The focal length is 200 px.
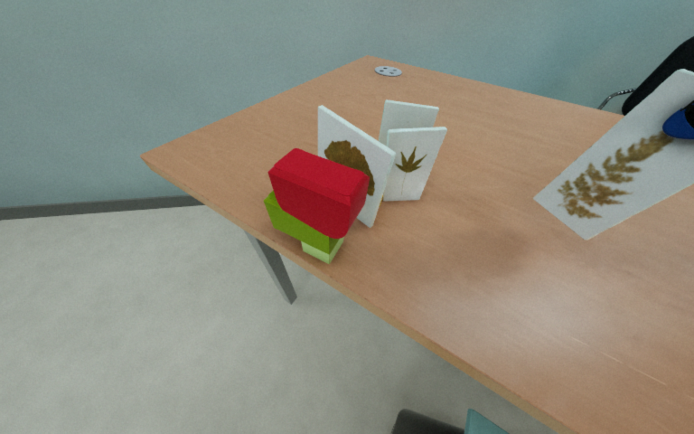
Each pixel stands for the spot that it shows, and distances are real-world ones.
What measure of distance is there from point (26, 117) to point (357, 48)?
1235 millimetres

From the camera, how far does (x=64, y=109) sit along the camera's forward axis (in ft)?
2.45

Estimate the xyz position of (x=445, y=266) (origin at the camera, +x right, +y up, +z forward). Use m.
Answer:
(0.101, -0.051, 0.211)

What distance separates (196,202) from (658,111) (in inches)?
58.29

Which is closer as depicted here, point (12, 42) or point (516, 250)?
point (516, 250)

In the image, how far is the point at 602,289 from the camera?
0.20 meters

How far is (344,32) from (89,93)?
928 millimetres

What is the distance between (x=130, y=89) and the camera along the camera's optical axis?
73.2cm

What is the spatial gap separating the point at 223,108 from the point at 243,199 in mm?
801

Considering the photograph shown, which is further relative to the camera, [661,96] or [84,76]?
[84,76]

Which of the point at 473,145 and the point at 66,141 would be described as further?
the point at 66,141

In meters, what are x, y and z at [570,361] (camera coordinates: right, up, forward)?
(0.180, -0.116, 0.164)

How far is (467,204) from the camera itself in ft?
0.88

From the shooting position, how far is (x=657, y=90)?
13.6 centimetres

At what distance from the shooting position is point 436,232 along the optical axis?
0.778 feet

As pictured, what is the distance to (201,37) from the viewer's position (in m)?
0.66

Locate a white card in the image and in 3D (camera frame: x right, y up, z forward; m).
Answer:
(658, 160), at (0.216, 0.039, 0.141)

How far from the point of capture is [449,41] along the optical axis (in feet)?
2.53
